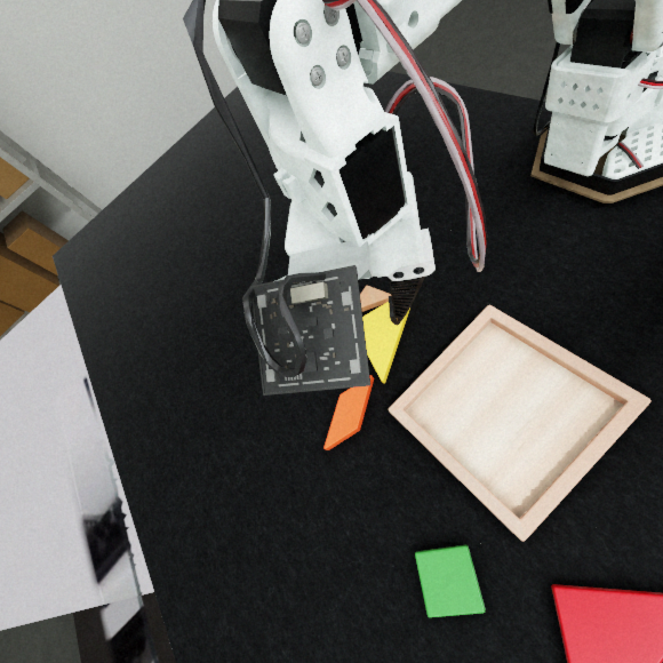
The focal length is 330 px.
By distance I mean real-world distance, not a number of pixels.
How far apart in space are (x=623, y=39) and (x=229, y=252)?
16.35 inches

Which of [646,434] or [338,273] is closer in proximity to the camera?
[338,273]

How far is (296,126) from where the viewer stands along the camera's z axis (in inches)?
5.02

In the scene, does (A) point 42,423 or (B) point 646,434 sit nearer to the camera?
(B) point 646,434

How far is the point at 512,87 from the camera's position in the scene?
4.876 feet

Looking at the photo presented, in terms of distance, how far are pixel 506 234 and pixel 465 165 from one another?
0.27 m

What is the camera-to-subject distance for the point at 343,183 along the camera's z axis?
4.55 inches

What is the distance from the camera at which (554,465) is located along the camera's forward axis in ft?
0.68

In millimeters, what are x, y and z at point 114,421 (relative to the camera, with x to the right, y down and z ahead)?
(-256, 108, 400)

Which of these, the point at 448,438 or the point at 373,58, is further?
the point at 448,438

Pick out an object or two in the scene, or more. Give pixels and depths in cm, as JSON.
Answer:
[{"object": "wooden tray", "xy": [517, 383], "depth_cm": 24.1}]

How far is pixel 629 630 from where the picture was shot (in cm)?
15.9

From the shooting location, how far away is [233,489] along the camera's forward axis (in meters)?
0.30

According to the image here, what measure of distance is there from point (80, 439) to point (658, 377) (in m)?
0.74

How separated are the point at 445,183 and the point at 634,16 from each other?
0.624 feet

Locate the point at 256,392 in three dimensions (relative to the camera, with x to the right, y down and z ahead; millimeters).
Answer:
(-75, 64, 338)

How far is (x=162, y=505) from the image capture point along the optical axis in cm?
32.0

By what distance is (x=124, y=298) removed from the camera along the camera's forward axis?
1.687 ft
